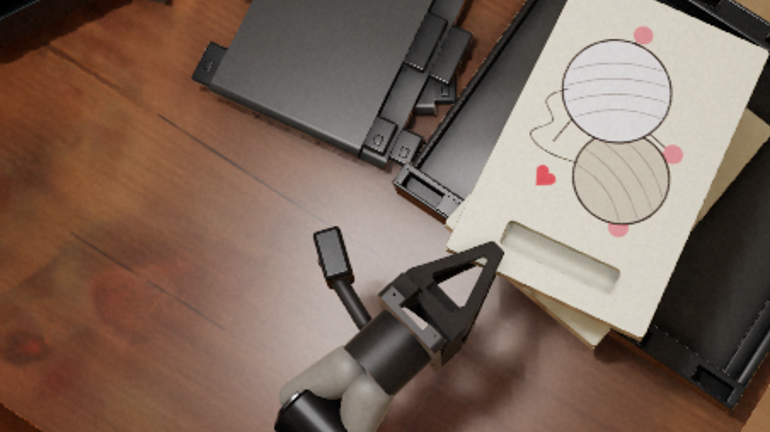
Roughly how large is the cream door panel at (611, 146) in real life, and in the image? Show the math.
Real span: about 27.4 cm
Edges: (542, 295), (675, 10)
Span in the image = sqrt((675 - 542)^2 + (295 - 10)^2) = 315 px
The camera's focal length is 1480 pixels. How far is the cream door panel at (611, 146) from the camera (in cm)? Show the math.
Distance = focal length * real span / span in the image = 1480 * 27.4 / 315 = 128.7 cm
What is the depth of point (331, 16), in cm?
140.7
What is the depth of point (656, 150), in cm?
123.2
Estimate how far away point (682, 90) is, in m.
1.249
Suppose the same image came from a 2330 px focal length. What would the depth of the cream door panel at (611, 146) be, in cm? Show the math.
Distance = focal length * real span / span in the image = 2330 * 27.4 / 315 = 202.7 cm
